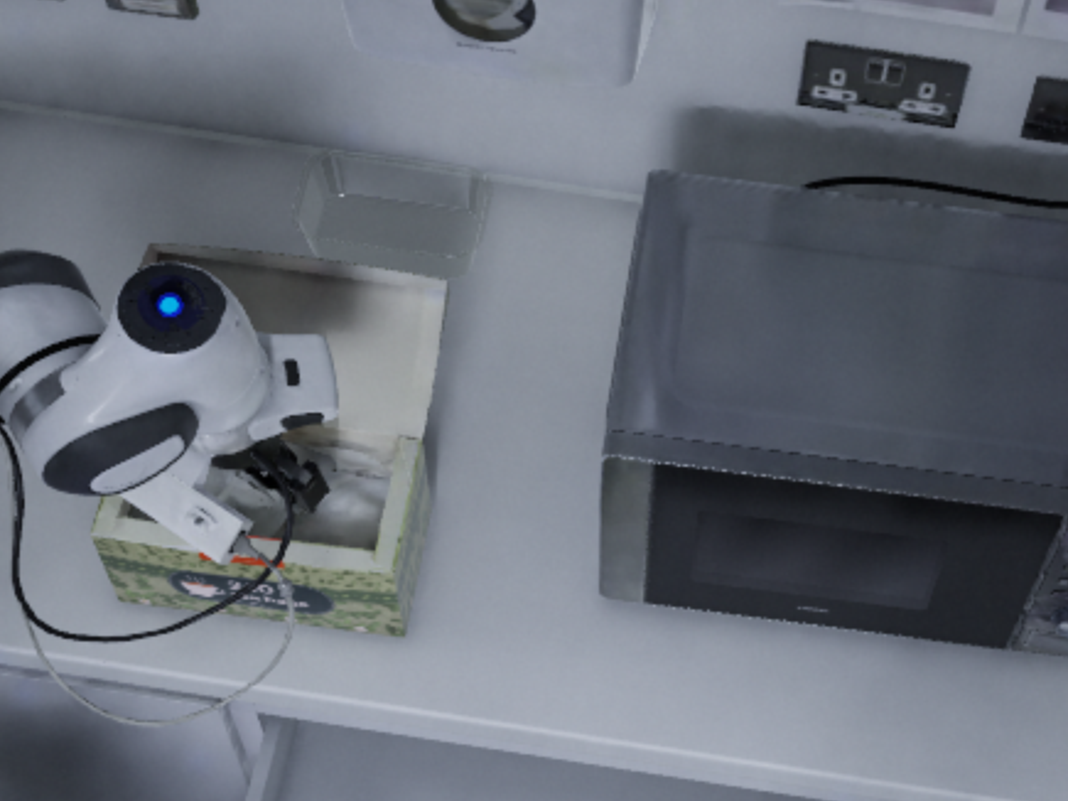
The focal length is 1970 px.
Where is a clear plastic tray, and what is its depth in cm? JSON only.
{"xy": [406, 224], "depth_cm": 190.7}
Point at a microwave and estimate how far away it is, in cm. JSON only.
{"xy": [936, 482], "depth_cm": 150.4}
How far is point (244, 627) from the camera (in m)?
1.699
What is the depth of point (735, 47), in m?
1.741
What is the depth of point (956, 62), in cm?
171.4
